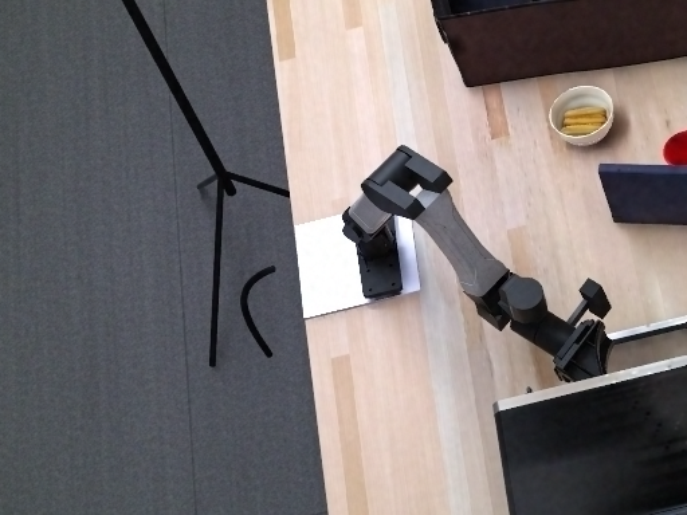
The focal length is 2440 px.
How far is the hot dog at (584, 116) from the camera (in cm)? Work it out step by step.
Physical size ≈ 6.8 cm
Opposite edges: (566, 118), (606, 115)
Apparent size = √((606 − 566)² + (118 − 115)²) = 40 px
Depth = focal length × physical size ÷ apparent size = 2440 × 6.8 ÷ 40 = 414.8 cm
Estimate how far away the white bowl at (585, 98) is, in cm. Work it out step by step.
Physical size ≈ 11.0 cm
Opposite edges: (549, 116), (613, 116)
Apparent size = 613 − 549 = 64 px
Depth = focal length × physical size ÷ apparent size = 2440 × 11.0 ÷ 64 = 419.4 cm
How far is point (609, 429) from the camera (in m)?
3.595
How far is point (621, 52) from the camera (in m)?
4.228
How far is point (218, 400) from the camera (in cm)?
507.2
